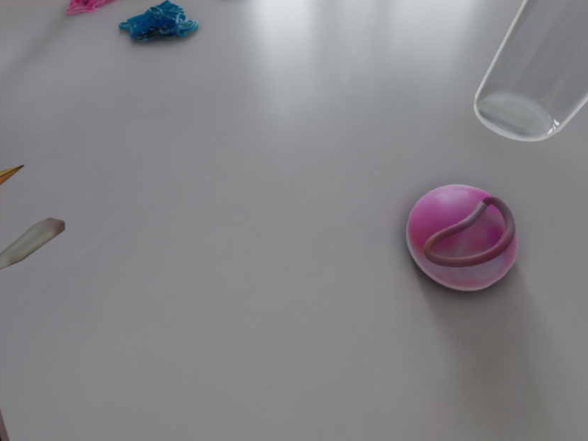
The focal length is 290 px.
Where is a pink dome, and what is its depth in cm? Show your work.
Location: (463, 232)
Endpoints: (447, 287), (476, 187)
Size in the image = sqrt((476 - 447)^2 + (287 - 187)^2) = 104 px
Physical size ≈ 4.5 cm
Depth = focal length * physical size / size in the image = 290 * 4.5 / 104 = 12.5 cm
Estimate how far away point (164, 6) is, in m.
0.246
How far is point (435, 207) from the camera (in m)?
0.124
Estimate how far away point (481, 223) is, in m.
0.114
